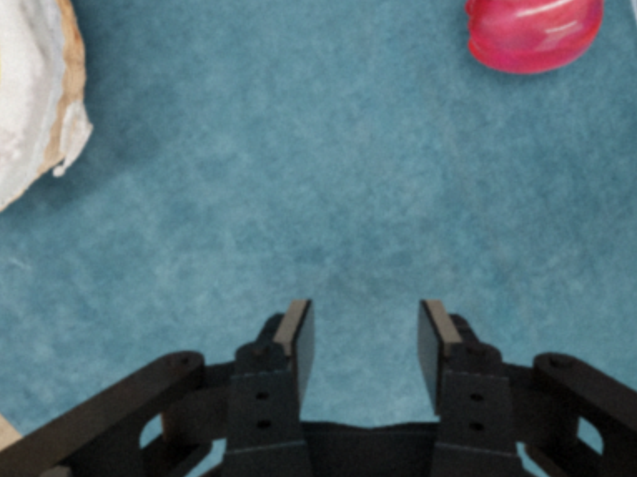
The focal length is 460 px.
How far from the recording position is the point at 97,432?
8.4 centimetres

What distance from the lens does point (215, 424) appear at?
10.9cm

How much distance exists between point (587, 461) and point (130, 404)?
0.10 metres

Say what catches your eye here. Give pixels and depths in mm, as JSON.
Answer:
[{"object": "red apple", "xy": [523, 22], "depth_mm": 288}]

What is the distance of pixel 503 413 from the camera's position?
0.246 ft

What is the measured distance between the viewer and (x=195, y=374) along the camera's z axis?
4.18 inches

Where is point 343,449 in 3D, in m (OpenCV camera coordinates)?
(0.005, 0.037, 0.077)

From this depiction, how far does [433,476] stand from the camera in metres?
0.06

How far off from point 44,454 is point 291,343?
58 millimetres

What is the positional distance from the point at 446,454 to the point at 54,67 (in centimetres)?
33.2

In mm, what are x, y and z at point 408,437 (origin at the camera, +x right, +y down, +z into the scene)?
(16, 36, 79)

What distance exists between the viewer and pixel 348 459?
7.4 cm

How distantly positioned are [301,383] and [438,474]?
0.245 feet

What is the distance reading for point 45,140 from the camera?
12.60 inches

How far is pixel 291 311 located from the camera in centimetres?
14.3
